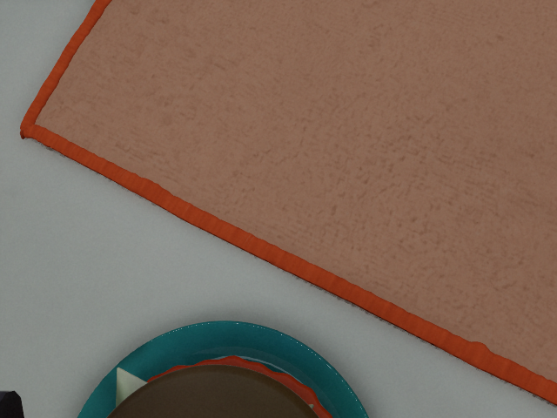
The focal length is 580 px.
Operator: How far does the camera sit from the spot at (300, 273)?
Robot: approximately 0.195 metres
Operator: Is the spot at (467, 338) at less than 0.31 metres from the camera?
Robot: yep
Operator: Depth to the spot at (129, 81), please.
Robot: approximately 0.232 metres
